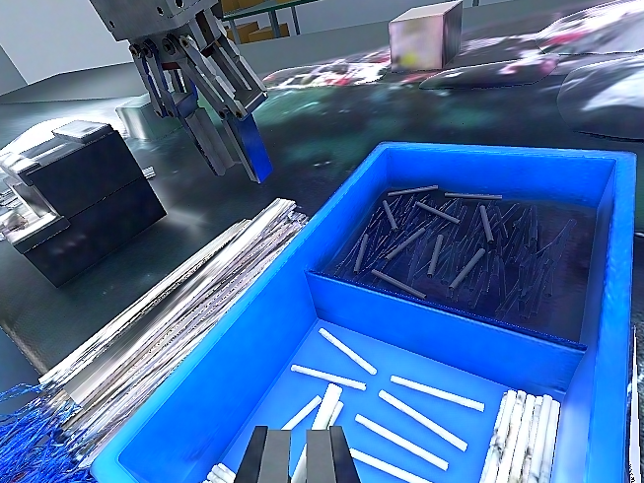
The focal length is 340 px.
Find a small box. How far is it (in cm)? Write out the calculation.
Position in the image: (417, 42)
Edges: (389, 39), (460, 34)
Apparent size = √((460 − 389)² + (39 − 34)²) = 71 px
Physical size ≈ 17.0 cm
Depth = focal length × physical size ÷ apparent size = 340 × 17.0 ÷ 71 = 81.4 cm
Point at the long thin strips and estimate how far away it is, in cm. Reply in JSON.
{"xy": [127, 397], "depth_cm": 24.9}
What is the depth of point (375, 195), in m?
0.363
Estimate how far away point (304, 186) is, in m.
0.528
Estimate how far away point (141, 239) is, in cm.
52.5
